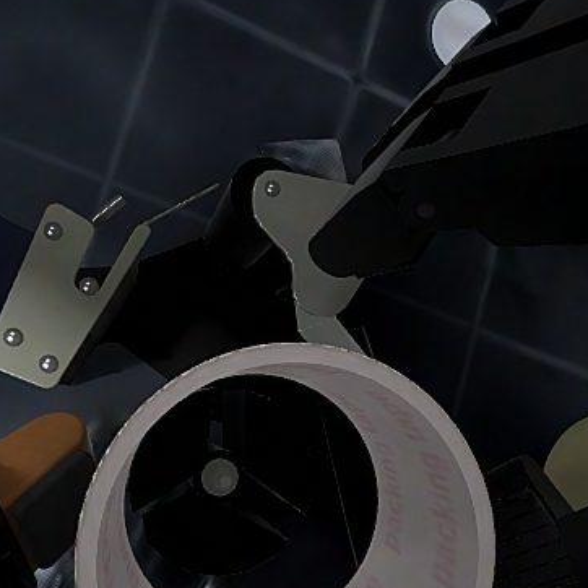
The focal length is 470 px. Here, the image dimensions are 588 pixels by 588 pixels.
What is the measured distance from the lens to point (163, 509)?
0.185m

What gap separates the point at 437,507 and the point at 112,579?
0.250 feet

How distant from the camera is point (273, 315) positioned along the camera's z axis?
0.233m

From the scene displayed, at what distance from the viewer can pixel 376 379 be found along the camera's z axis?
9.6 centimetres

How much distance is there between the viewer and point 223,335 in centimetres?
22.2

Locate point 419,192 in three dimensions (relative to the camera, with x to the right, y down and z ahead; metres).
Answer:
(0.020, -0.015, 0.091)

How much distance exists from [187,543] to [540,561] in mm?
112

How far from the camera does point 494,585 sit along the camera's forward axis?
0.336 ft

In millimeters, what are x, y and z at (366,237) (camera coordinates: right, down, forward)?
(13, -10, 106)

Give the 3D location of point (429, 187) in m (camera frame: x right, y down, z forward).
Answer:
(0.021, -0.016, 0.089)

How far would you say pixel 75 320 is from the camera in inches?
5.65

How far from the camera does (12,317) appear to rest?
13.7cm

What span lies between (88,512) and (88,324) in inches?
3.15

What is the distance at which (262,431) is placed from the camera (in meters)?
0.174

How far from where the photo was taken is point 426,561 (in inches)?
4.29
